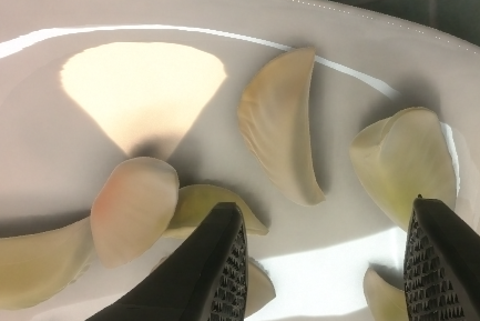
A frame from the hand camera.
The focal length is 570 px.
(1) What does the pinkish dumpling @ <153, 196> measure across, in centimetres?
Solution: Something like 2.7 centimetres.
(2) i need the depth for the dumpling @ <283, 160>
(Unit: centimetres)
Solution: I'd say 18.4 centimetres.
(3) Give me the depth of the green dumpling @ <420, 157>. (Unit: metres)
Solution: That's 0.196 metres.
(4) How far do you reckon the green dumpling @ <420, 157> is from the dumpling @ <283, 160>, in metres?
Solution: 0.048 metres
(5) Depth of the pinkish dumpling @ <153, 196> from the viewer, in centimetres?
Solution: About 19.9 centimetres from the camera.
